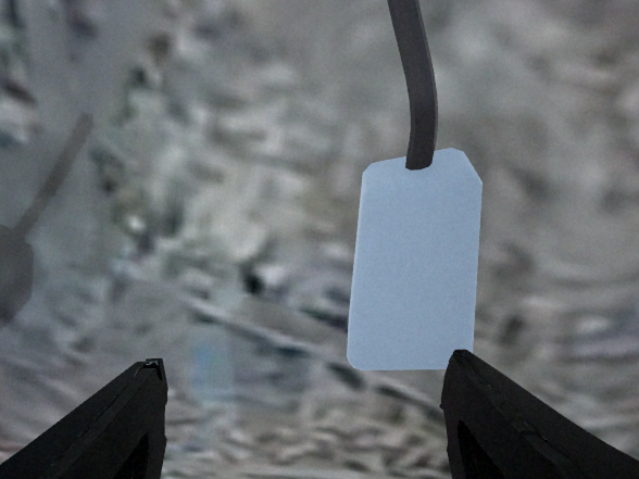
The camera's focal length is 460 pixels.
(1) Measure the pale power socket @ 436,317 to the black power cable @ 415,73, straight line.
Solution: About 6.3 cm, straight-line.
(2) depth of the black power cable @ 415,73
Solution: Roughly 10.5 cm.
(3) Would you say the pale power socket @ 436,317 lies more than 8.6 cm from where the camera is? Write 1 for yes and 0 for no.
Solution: 1
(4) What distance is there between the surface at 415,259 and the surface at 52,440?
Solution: About 8.4 cm, straight-line.
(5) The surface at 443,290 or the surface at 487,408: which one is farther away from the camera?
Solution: The surface at 443,290 is further away.
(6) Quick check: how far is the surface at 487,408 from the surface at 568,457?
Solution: That's roughly 1.7 cm.
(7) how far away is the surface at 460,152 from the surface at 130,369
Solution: I get 9.4 cm.
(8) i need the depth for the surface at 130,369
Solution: About 8.8 cm.
